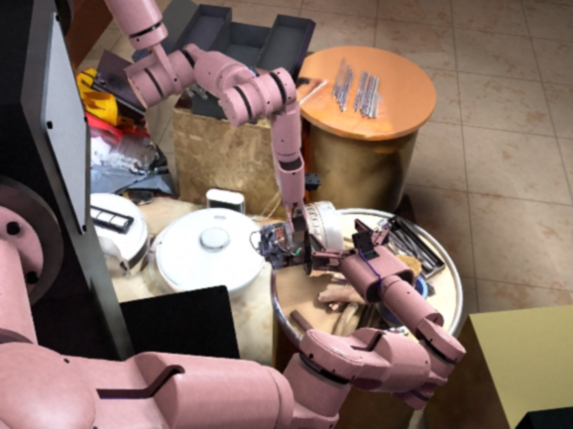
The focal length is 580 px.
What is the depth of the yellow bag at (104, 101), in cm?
204.0
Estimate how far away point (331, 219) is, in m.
1.123
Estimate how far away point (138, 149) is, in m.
2.062
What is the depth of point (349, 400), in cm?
117.3
